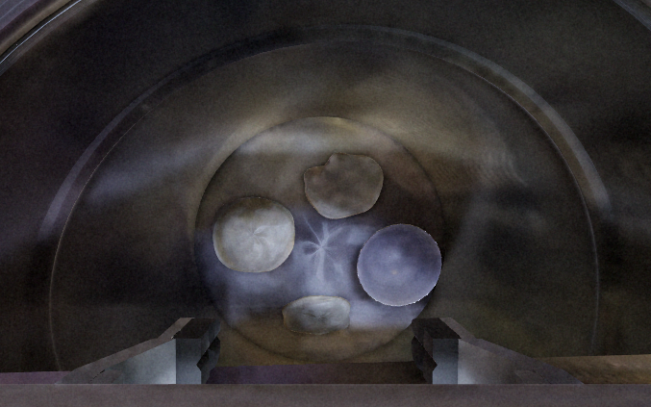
Operator: Tell me the distance from the camera to the point at (368, 170).
Robot: 434 mm.
Operator: What's the 3D distance the point at (254, 196) to the flat irregular slab @ (335, 193)?
Robot: 146 mm.
Operator: Range to the flat irregular slab @ (335, 193)?
Robot: 432 mm.
Operator: So how far away from us is the flat oblong slab @ (319, 310) in this picture?
Robot: 457 mm.
Operator: At what distance from the camera does the bowl @ (413, 264) appear?
Robot: 465 mm.
Operator: When you look at this picture and think about how far things are from the camera, which would you say is nearer, the point at (254, 196) or the point at (390, 104)?
Robot: The point at (390, 104).
